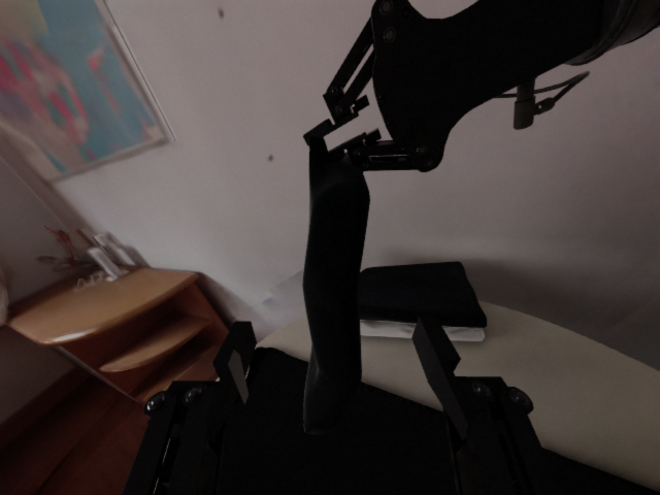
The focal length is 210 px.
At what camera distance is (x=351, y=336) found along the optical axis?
0.492 ft

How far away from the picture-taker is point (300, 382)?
0.367m

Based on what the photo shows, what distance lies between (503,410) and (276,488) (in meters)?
0.346

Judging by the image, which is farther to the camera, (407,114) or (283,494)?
(283,494)

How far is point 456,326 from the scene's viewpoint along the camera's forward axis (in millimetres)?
368

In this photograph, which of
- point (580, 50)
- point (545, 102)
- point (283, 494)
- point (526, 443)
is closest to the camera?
point (526, 443)

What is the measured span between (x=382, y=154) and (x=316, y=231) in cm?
7.2

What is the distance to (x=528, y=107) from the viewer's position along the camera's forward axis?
122 mm

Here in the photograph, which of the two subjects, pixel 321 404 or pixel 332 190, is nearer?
pixel 332 190

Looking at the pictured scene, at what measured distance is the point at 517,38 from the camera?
10.1 cm

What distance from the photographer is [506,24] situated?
98mm

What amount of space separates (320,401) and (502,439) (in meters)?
0.161

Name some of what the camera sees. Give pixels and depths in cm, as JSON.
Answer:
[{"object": "folded black shirt", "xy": [331, 331], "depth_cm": 14.9}]

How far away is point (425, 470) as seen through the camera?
25.0 centimetres

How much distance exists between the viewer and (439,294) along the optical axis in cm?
41.1

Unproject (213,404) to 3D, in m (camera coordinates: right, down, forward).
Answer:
(-0.035, 0.048, 0.064)

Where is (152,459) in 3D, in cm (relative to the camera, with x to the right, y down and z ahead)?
(-4.5, 5.4, 5.4)

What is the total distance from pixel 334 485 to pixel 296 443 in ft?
0.223
